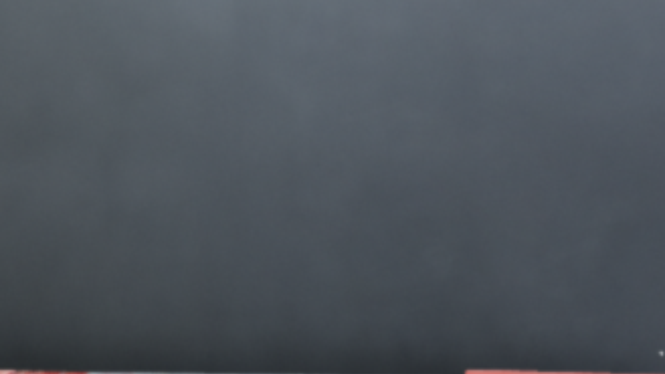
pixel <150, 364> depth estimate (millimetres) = 282
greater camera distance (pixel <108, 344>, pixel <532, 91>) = pixel <532, 91>
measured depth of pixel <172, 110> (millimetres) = 355
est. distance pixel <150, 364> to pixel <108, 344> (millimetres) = 11
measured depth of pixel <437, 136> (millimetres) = 336
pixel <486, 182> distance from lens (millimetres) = 319
